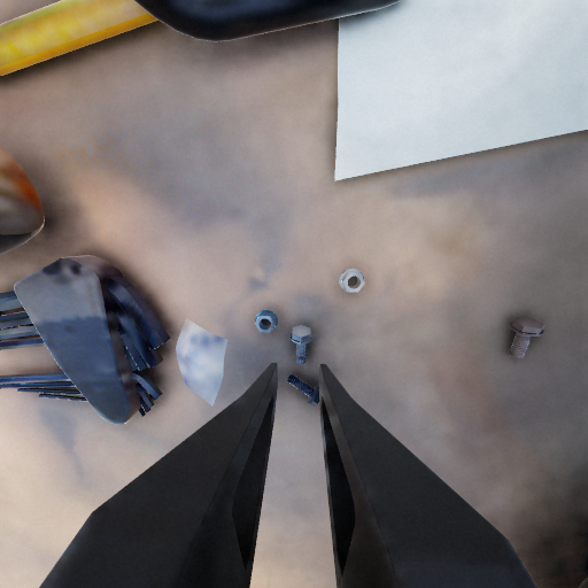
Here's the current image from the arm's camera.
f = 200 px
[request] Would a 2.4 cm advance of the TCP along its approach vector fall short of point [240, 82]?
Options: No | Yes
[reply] Yes
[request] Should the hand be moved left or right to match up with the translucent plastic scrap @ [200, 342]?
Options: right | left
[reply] left
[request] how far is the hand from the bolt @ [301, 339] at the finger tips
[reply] 1.7 cm
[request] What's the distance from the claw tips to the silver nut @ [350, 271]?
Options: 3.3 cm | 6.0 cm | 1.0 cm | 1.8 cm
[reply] 6.0 cm
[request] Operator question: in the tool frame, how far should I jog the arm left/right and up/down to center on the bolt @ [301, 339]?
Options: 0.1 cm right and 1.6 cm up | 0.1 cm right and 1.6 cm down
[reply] 0.1 cm right and 1.6 cm up
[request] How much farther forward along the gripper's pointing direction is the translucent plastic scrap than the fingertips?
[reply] 1.2 cm
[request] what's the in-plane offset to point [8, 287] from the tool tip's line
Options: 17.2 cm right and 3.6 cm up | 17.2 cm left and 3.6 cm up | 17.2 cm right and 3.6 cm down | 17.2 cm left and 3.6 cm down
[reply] 17.2 cm left and 3.6 cm up
